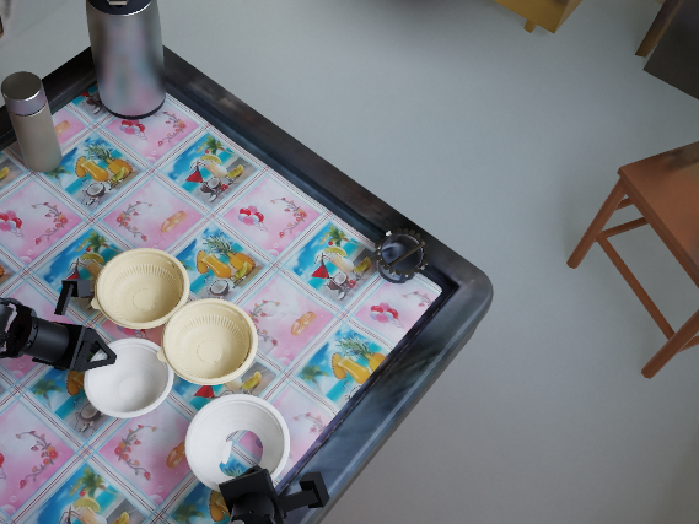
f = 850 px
What's the front-to-back distance from the white bowl at pixel [265, 417] to the point at [112, 114], relative to the camera?
[A] 1.0 feet
[B] 0.6 feet
[A] 1.0 feet
How much distance lies between the white bowl at pixel [265, 417] and the cream bowl at pixel [125, 292], point to point?
[A] 1.8 feet
[B] 0.4 feet
[C] 0.7 feet
[D] 1.1 feet
[D] 1.1 feet
Would you say the point at [132, 98] is behind the point at [272, 441], depth-wise, from the camera's view?
[A] No
[B] Yes
[B] Yes
Which of the point at [241, 394] and the point at [138, 106] is the camera farther from?
[A] the point at [241, 394]
[B] the point at [138, 106]
[B] the point at [138, 106]
distance from the point at [155, 318] to the silver thermos jug at pixel [129, 52]?
[A] 0.9 feet
[B] 1.5 feet
[B] 1.5 feet
What is the depth value of the cream bowl at pixel [125, 292]?
[A] 1.2 feet
[B] 9.3 feet
[C] 2.4 feet
[D] 4.7 feet
[D] 4.7 feet
